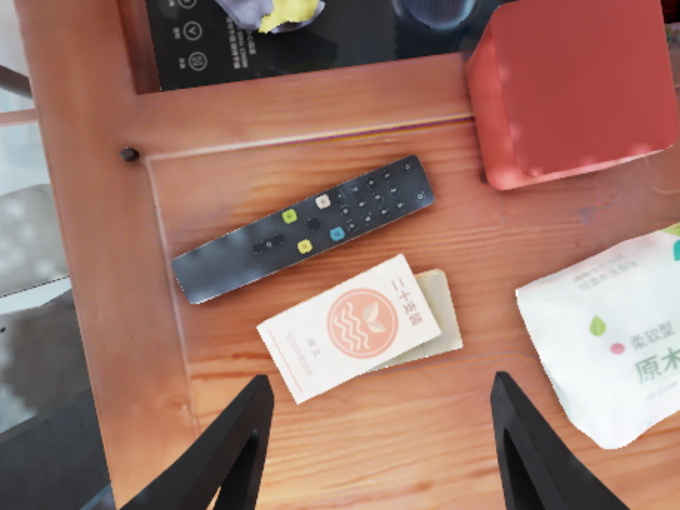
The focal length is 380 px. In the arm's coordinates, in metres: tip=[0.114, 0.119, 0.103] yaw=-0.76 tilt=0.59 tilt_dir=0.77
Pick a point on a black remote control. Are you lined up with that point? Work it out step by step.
Black remote control: at (337, 209)
Going straight down, the gripper lands at: (384, 310)
Gap right in the image ≈ -0.031 m
Gap up in the image ≈ 0.063 m
Image right, in the arm's axes = (cos(yaw), sin(yaw)) = (cos(-0.76), sin(-0.76)) = (0.725, -0.689)
Image up, in the arm's axes = (-sin(yaw), cos(yaw)) = (0.689, 0.725)
Move = gap right × image right + gap up × image up = -0.031 × (0.725, -0.689) + 0.063 × (0.689, 0.725) = (0.021, 0.067) m
Goal = tip + move = (0.114, 0.119) + (0.021, 0.067) = (0.135, 0.186) m
Distance to move = √(0.021² + 0.067²) = 0.070 m
Lined up (within 0.02 m)? 0.070 ≥ 0.02, so no
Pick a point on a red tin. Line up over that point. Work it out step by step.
Red tin: at (563, 61)
Going straight down, the gripper lands at: (384, 310)
Gap right in the image ≈ 0.097 m
Gap up in the image ≈ 0.139 m
Image right, in the arm's axes = (cos(yaw), sin(yaw)) = (cos(-0.76), sin(-0.76)) = (0.725, -0.689)
Image up, in the arm's axes = (-sin(yaw), cos(yaw)) = (0.689, 0.725)
Move = gap right × image right + gap up × image up = 0.097 × (0.725, -0.689) + 0.139 × (0.689, 0.725) = (0.166, 0.034) m
Goal = tip + move = (0.114, 0.119) + (0.166, 0.034) = (0.280, 0.153) m
Distance to move = √(0.166² + 0.034²) = 0.169 m
Lined up before the move (within 0.02 m)? 0.169 ≥ 0.02, so no
